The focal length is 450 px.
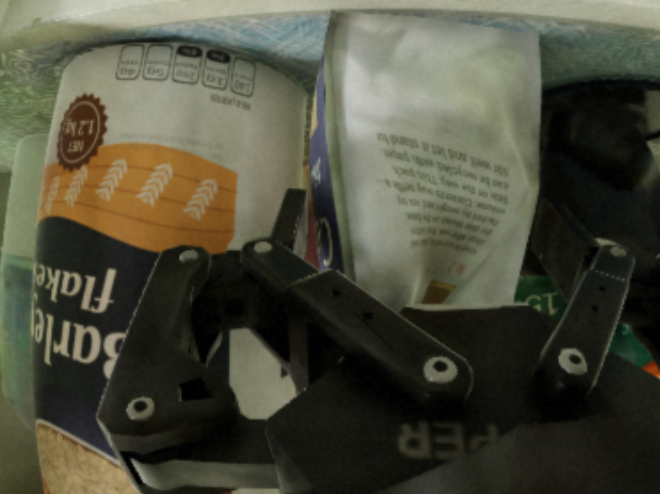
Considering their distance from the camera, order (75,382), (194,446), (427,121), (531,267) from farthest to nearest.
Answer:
(531,267)
(75,382)
(427,121)
(194,446)

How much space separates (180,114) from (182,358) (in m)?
0.103

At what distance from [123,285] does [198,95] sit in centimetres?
7.3

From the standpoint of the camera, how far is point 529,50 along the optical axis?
0.133m

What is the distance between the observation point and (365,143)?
121mm

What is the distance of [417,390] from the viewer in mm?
71

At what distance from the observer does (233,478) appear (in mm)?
72

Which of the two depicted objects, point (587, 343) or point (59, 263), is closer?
point (587, 343)

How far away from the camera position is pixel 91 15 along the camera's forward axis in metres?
0.130

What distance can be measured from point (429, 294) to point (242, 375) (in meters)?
0.075

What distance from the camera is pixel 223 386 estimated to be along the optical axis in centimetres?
7.4

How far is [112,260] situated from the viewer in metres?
0.143

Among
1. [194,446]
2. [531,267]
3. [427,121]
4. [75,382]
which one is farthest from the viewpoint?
[531,267]

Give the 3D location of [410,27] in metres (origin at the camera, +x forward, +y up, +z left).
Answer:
(0.130, 0.070, -0.025)

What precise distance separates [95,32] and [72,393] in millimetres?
135

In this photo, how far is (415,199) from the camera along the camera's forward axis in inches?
4.80

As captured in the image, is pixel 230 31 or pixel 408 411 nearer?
pixel 408 411

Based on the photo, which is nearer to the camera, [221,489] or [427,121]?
[221,489]

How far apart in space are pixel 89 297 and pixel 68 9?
105mm

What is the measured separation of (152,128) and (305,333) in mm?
98

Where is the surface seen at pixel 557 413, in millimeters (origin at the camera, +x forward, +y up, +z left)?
(70, -31, -40)

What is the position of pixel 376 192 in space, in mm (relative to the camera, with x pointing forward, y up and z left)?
(120, 15, -12)

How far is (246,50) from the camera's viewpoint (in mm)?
163
